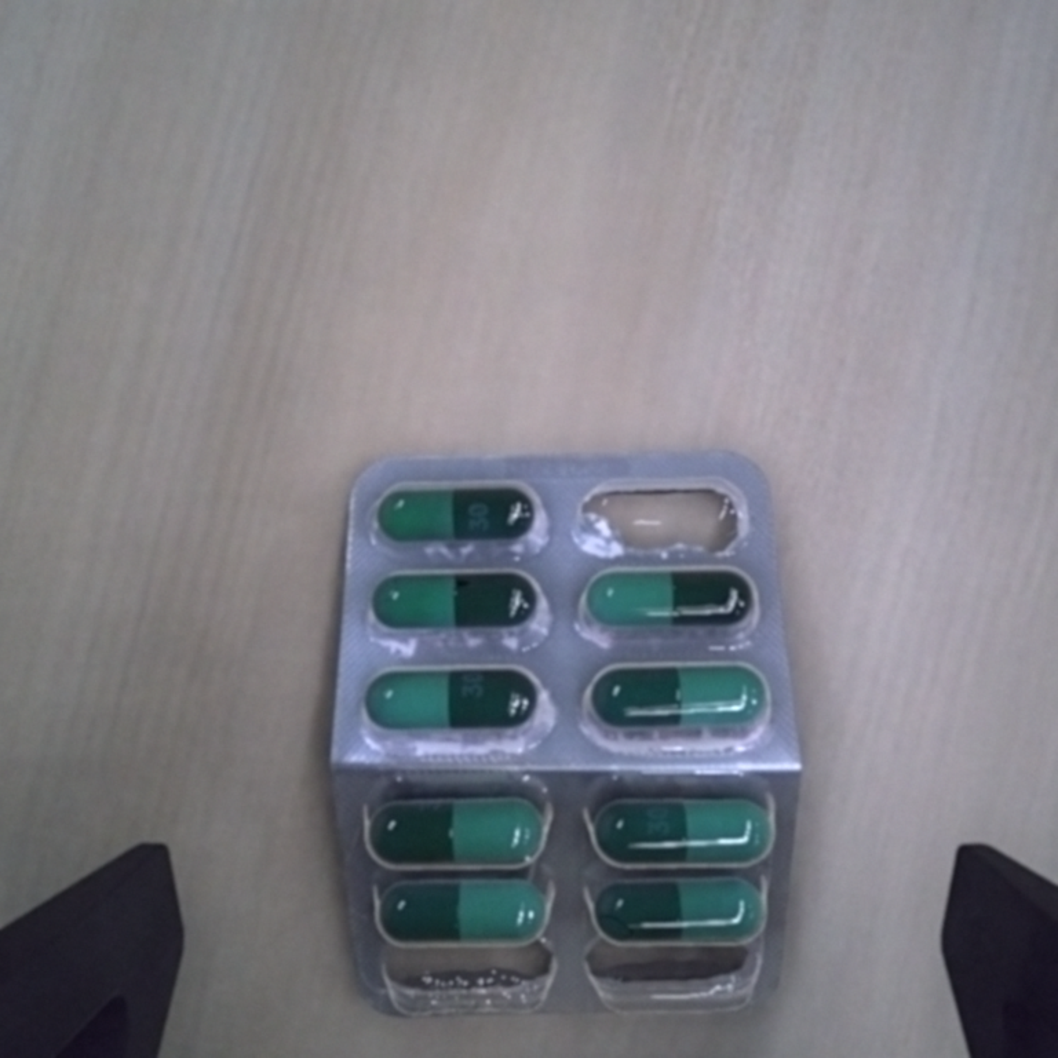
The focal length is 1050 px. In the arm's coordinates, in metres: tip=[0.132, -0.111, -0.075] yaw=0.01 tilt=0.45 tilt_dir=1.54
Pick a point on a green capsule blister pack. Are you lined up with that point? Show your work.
Green capsule blister pack: at (480, 807)
Going straight down, the gripper lands at: (555, 839)
Offset right in the picture ≈ -0.009 m
Offset up in the picture ≈ 0.005 m
Picture right, in the arm's axes = (cos(yaw), sin(yaw)) = (cos(0.01), sin(0.01)) = (1.000, 0.010)
Picture up, in the arm's axes = (-sin(yaw), cos(yaw)) = (-0.010, 1.000)
Move = offset right × picture right + offset up × picture up = -0.009 × (1.000, 0.010) + 0.005 × (-0.010, 1.000) = (-0.009, 0.005) m
New position = tip + move = (0.132, -0.111) + (-0.009, 0.005) = (0.123, -0.106) m
Length of the move = √((-0.009)² + 0.005²) = 0.010 m
Lined up (within 0.02 m)? 0.010 < 0.02, so yes
